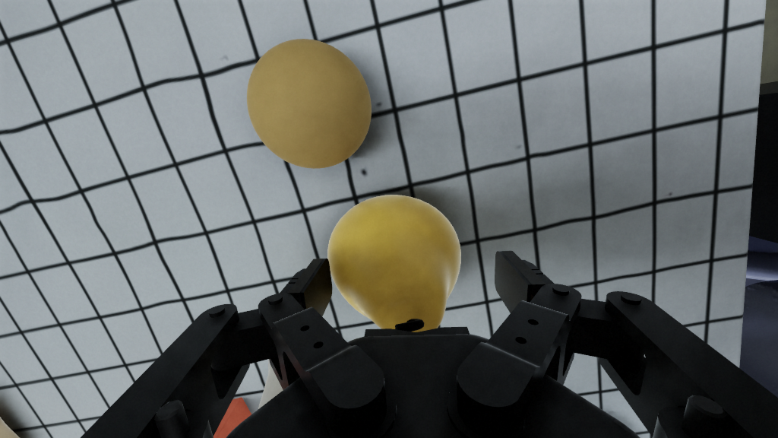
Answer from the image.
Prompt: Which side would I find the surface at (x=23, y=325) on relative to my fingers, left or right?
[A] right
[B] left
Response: B

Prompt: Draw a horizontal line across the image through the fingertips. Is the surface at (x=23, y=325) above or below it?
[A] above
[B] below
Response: B

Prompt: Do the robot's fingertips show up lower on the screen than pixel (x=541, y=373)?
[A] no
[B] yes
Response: A

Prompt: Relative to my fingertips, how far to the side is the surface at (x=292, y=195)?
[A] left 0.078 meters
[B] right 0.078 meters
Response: A

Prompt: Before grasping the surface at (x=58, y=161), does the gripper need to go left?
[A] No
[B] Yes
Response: B

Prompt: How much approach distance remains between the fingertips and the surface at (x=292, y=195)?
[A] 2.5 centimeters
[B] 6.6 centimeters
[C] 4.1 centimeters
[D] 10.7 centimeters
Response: C

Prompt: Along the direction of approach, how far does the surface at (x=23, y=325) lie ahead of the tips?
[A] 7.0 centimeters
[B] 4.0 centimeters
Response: B

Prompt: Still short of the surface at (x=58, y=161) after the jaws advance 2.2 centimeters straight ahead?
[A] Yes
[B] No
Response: A

